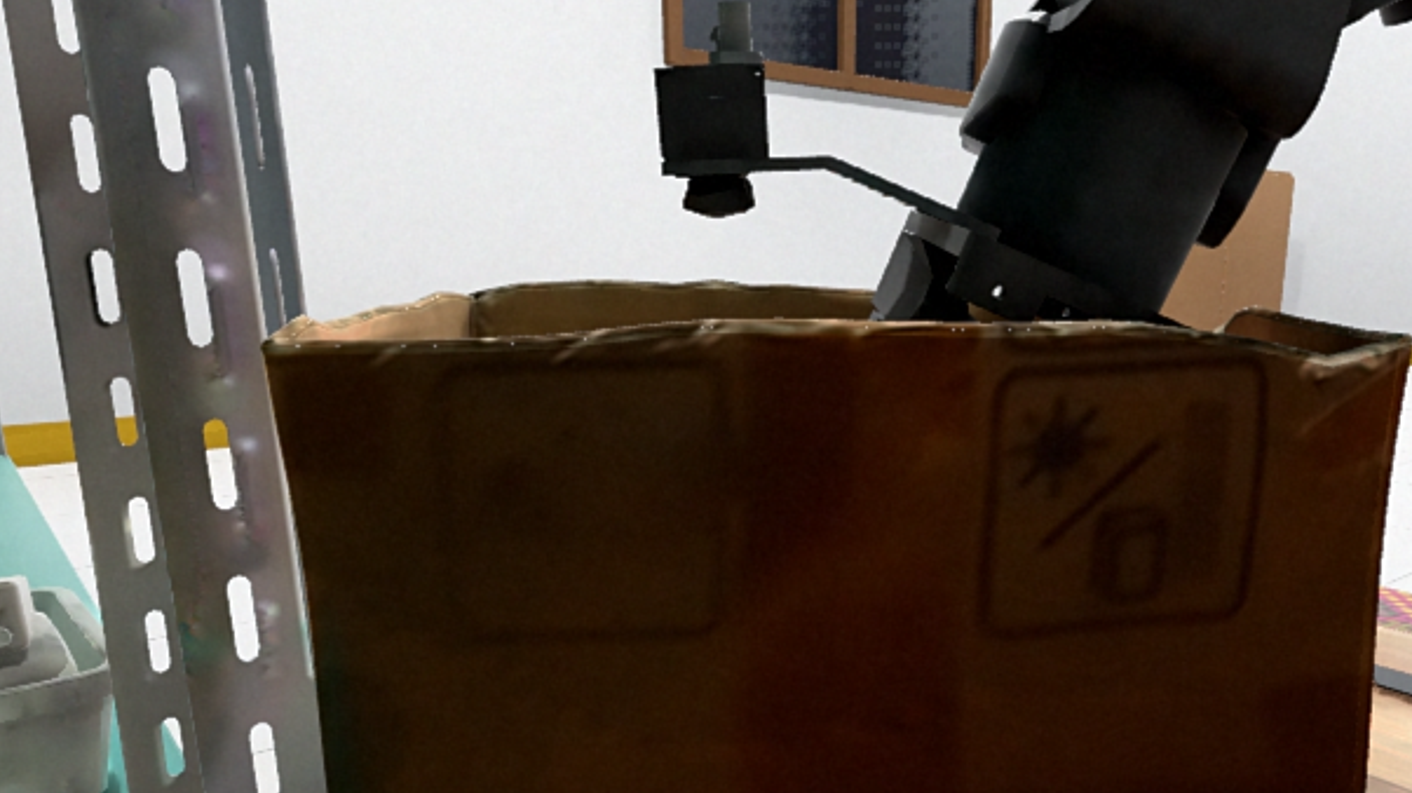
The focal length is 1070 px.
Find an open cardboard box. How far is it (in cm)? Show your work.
Location: (1073, 599)
Opposite edges: (307, 609), (1383, 555)
Apparent span = √((1383 − 307)² + (609 − 555)²) = 1077 px
Physical span ≈ 22.0 cm
Distance = focal length × physical span ÷ apparent span = 1070 × 22.0 ÷ 1077 = 21.9 cm
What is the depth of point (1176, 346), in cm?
20.8
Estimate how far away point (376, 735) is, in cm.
21.7
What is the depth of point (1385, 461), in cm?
22.1
